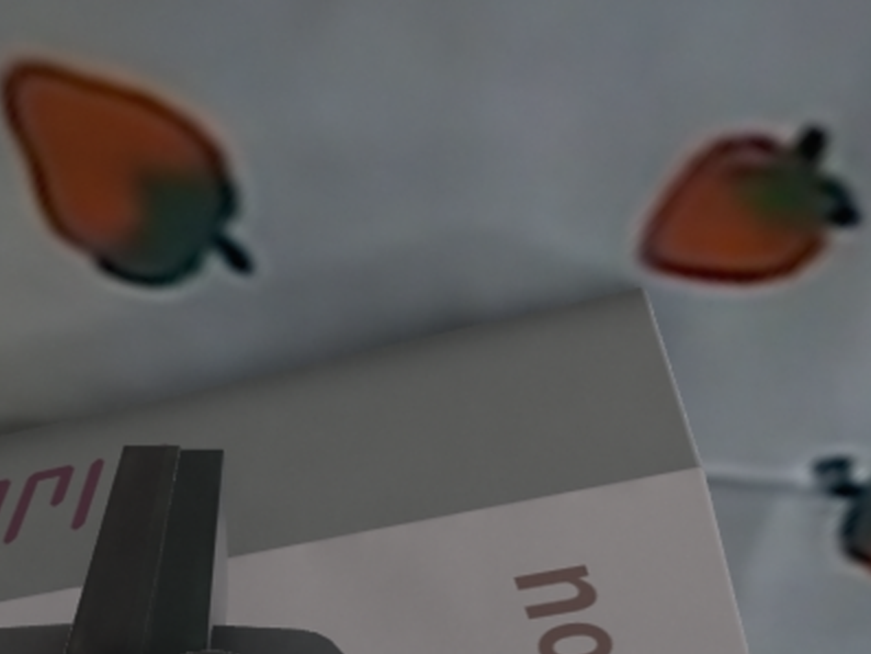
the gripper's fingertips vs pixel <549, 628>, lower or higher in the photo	higher
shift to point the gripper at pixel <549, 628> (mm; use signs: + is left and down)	(-53, +39)
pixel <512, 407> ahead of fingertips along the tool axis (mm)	46
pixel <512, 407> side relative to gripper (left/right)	right
